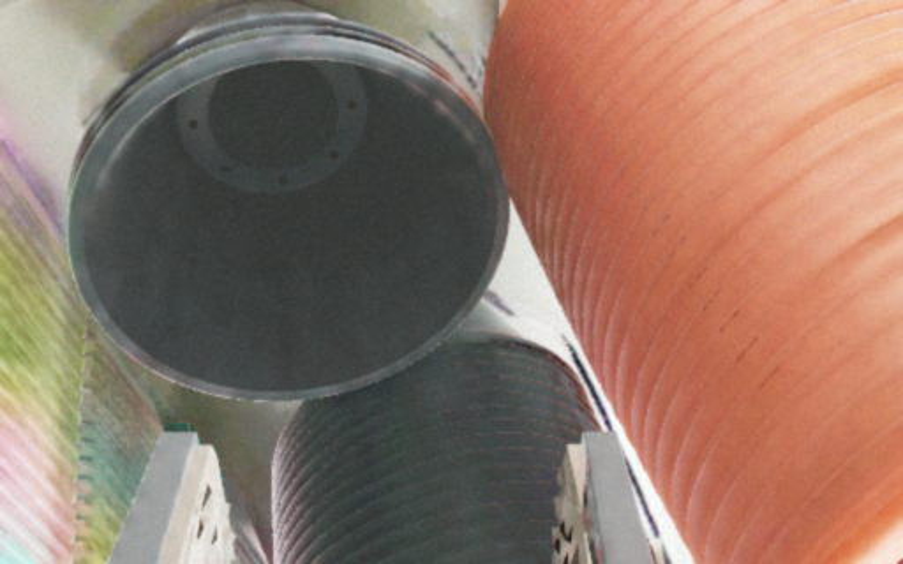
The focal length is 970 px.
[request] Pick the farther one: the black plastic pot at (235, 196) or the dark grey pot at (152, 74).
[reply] The black plastic pot.
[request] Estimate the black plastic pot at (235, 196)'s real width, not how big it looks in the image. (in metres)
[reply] 0.296 m.
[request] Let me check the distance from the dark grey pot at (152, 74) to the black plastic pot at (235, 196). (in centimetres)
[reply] 26.7 cm.
